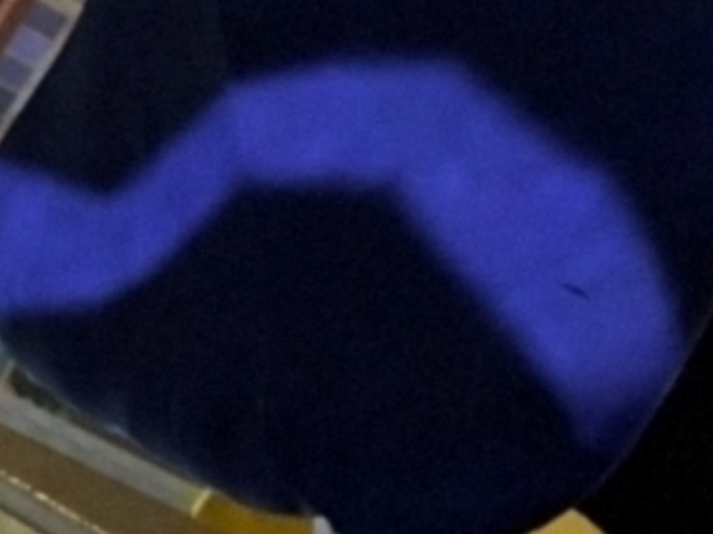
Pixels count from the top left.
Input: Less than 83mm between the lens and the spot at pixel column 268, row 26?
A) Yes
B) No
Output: B)
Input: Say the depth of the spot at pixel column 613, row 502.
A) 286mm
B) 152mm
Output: B)
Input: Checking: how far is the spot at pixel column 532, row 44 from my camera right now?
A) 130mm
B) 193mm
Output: A)
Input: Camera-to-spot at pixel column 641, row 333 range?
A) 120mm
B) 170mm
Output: A)
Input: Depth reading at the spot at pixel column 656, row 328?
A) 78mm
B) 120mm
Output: B)
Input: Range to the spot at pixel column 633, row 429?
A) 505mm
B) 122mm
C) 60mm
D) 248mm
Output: B)
